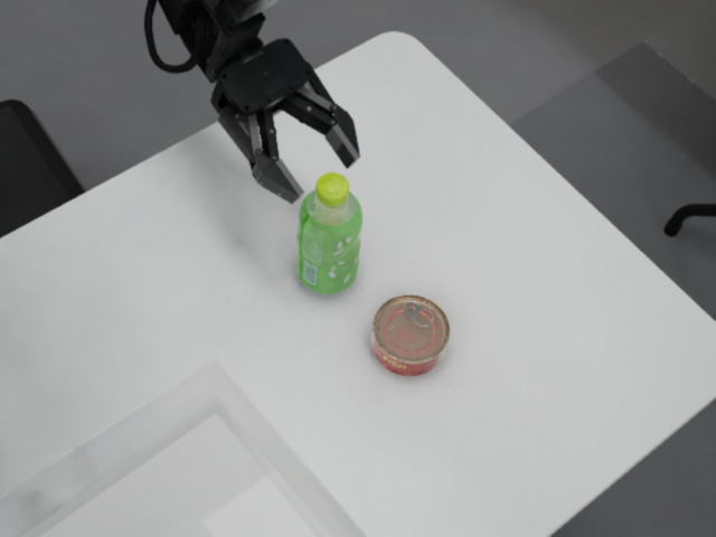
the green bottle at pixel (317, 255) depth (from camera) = 96.3 cm
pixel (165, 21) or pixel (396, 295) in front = pixel (396, 295)
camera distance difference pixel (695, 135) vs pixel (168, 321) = 119.7 cm
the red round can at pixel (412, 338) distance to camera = 97.6 cm
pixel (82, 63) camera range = 221.6 cm
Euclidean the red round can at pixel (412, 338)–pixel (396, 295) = 7.1 cm
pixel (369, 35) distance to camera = 230.7 cm
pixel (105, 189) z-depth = 108.1 cm
